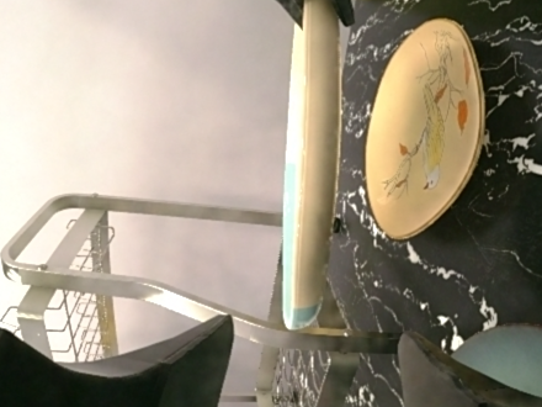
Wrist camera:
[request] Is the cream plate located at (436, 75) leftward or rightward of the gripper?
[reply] Should be right.
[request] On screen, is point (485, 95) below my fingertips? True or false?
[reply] False.
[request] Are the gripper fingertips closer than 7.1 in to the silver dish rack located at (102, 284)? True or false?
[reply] false
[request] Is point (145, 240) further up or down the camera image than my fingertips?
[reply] In the camera image, point (145, 240) appears further up.
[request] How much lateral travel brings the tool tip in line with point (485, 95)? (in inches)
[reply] Close to 4.7 in to the right.
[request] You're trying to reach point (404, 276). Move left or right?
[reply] Confirmed: right.
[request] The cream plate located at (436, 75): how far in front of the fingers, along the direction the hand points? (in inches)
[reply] 10.6 in from the fingertips.
